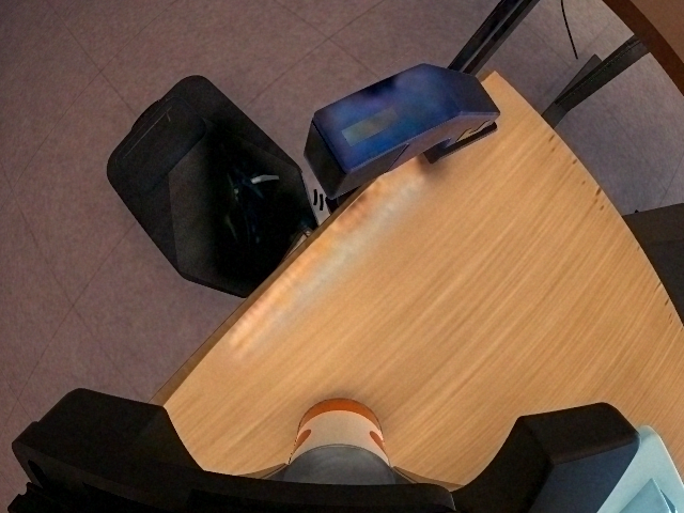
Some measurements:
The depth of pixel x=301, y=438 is 14.0 centimeters.
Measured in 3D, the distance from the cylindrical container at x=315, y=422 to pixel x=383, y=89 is 14.4 centimeters.
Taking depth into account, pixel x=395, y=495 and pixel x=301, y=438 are 12.4 centimeters apart.
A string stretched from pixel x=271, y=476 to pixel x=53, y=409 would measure 8.4 centimeters.
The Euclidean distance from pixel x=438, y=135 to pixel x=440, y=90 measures 2.2 centimeters.
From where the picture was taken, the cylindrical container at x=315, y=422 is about 15.0 centimeters away.
